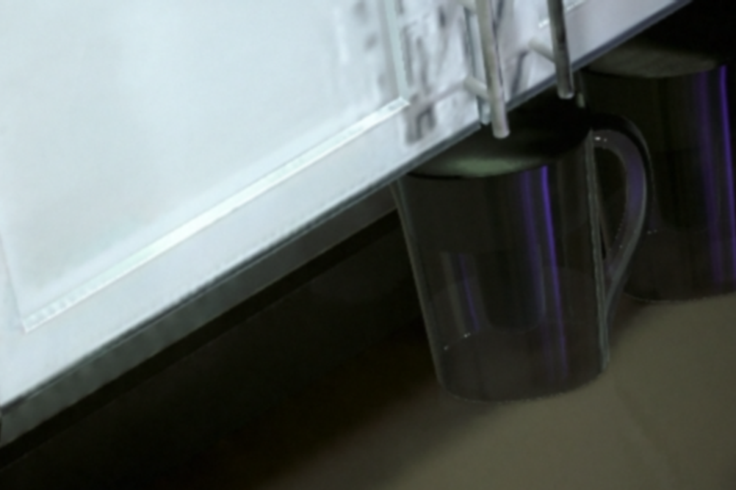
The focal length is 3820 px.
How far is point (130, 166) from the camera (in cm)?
251.5
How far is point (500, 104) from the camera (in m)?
2.642
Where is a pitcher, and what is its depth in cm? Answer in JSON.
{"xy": [487, 293], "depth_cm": 304.8}
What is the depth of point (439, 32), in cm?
262.6
